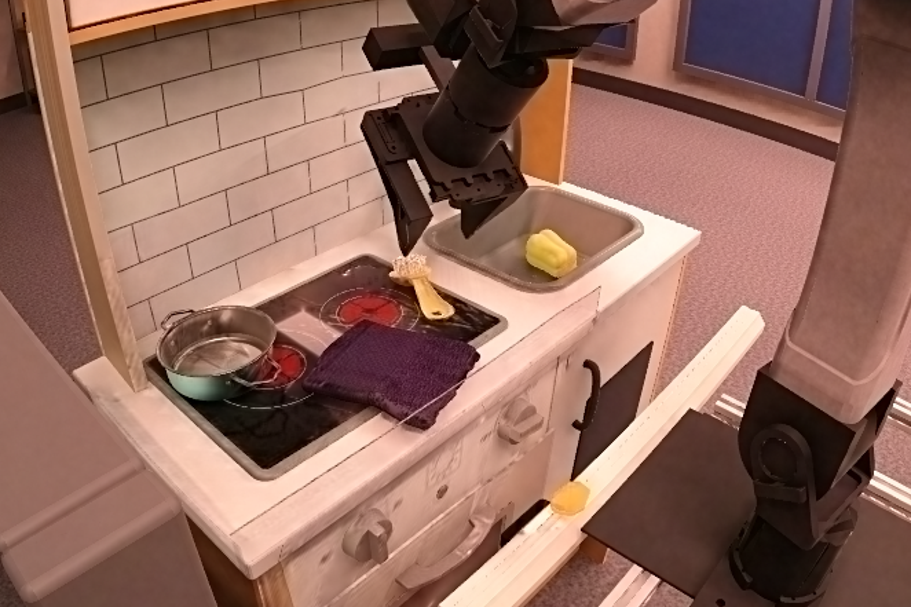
### Set the gripper width for the metal pan at (241, 351): how wide is it? In cm, please. Digits only.
9.3

### Along the viewing direction, how far away is the oven knob at (363, 540)? In cm, please. Digits only.
49.4

### Please estimate how far the purple cloth at (374, 350) lies from the oven knob at (363, 540). In cm, please. Digits only.
15.7

